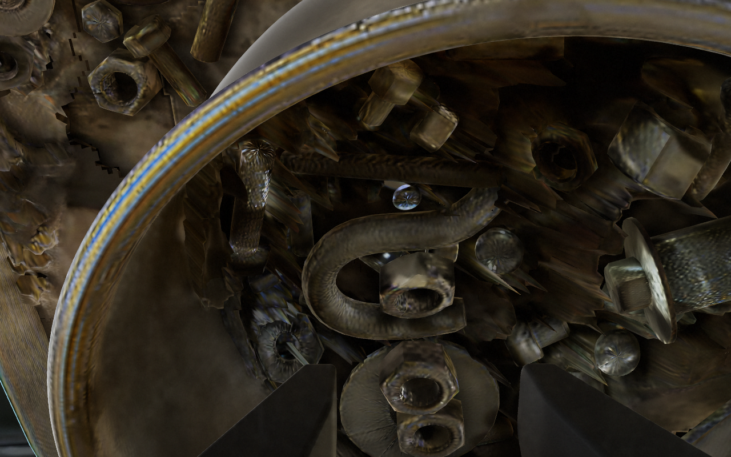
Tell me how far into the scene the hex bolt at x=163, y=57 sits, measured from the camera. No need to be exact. 19cm
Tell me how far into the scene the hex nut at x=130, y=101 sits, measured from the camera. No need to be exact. 20cm
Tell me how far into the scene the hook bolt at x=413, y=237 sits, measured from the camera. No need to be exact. 15cm
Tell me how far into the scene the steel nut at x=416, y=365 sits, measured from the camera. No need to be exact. 16cm
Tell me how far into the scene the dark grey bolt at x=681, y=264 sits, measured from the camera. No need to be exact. 13cm
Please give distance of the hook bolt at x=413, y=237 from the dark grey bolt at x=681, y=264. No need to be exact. 5cm
